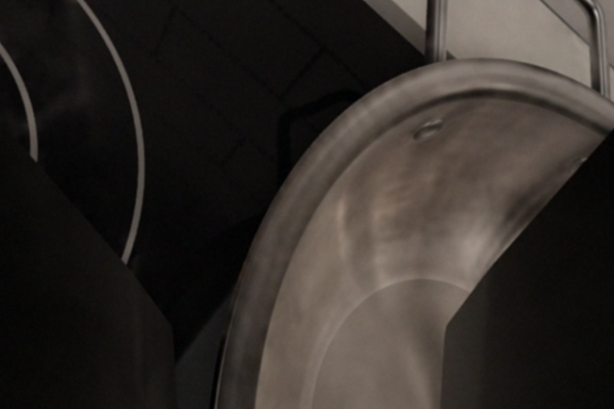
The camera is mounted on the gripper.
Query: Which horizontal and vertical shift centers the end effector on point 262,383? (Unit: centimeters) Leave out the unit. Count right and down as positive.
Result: (-0.6, +1.2)
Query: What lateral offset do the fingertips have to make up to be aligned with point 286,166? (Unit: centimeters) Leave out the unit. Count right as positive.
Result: -0.4
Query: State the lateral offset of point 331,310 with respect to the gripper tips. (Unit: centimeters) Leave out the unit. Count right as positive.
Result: +0.3
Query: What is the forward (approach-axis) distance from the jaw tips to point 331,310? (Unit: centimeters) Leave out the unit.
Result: 3.2
